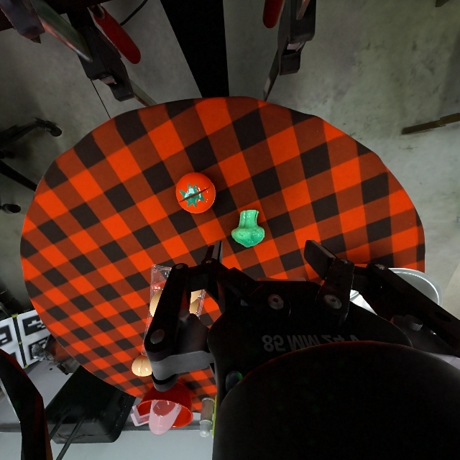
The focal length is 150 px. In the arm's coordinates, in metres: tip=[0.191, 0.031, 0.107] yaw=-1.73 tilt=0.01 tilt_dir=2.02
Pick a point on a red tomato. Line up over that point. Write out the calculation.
Red tomato: at (192, 185)
Where the gripper would land: (252, 223)
Offset right in the image ≈ -0.087 m
Offset up in the image ≈ 0.059 m
Image right, in the arm's axes = (cos(yaw), sin(yaw)) = (cos(-1.73), sin(-1.73)) = (-0.159, -0.987)
Image up, in the arm's axes = (-sin(yaw), cos(yaw)) = (0.987, -0.159)
Move = offset right * image right + offset up * image up = -0.087 * (-0.159, -0.987) + 0.059 * (0.987, -0.159) = (0.072, 0.076) m
New position = tip + move = (0.191, 0.031) + (0.072, 0.076) = (0.263, 0.107) m
Distance to move = sqrt(0.072^2 + 0.076^2) = 0.105 m
Lined up to begin with (within 0.02 m)? 0.105 >= 0.02, so no
